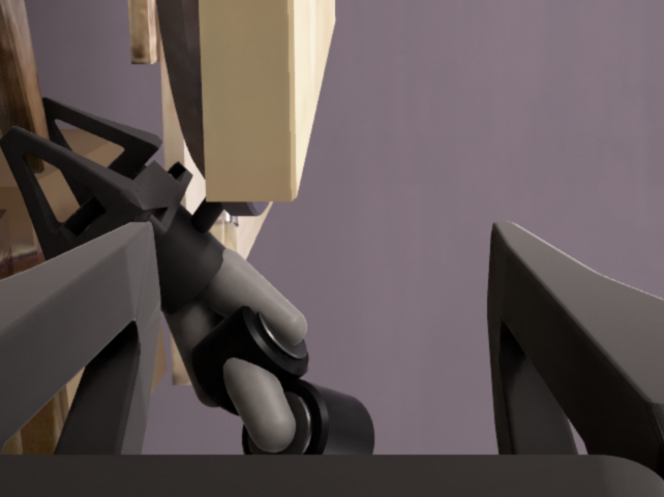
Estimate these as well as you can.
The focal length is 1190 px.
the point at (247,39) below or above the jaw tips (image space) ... above
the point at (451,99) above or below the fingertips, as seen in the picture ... above
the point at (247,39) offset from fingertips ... 0.7 inches to the left; 0.0 inches up; 3.0 inches forward
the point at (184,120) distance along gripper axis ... 5.2 inches
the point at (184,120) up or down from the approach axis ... down
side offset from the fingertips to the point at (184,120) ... 1.6 inches to the left
